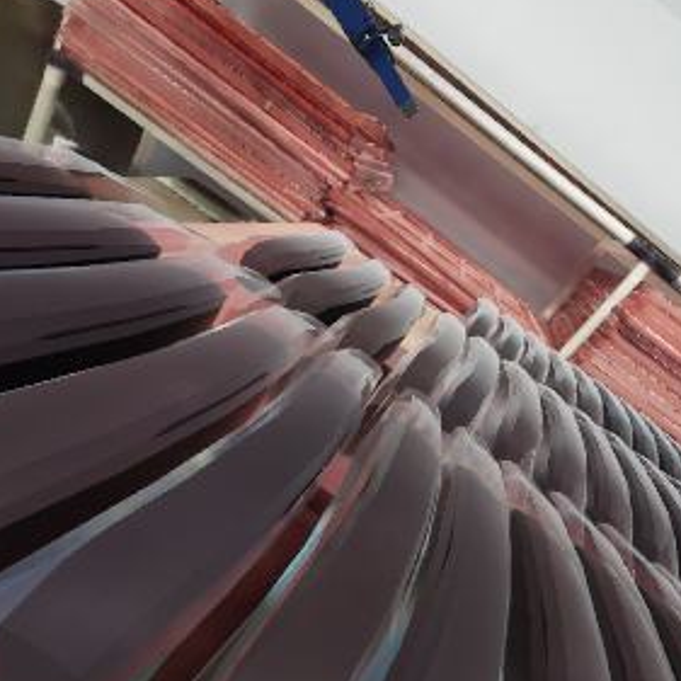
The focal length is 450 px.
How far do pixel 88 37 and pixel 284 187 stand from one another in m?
0.47

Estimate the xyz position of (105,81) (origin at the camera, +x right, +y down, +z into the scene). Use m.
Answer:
(-0.469, -0.557, 1.135)

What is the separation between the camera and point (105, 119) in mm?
1446

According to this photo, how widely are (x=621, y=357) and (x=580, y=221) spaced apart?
0.50 meters

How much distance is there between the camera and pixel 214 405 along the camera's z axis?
8.3 centimetres

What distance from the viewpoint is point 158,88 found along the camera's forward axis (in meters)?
1.06

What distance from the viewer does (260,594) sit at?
127 millimetres

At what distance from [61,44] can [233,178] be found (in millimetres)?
440

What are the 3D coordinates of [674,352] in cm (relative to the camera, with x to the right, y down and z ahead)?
(74.9, 2.7, 84.2)

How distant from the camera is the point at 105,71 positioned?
3.652 feet

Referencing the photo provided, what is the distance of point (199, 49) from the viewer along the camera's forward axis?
1014mm

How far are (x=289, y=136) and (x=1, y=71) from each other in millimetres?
619

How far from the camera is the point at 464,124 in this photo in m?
1.22

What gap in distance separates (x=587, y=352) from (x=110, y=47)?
1.19m

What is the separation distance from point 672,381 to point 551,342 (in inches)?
13.46

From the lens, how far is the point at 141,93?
1.09 meters

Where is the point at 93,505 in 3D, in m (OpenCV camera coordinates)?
(-0.033, 0.024, 0.072)

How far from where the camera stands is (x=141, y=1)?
1.02m
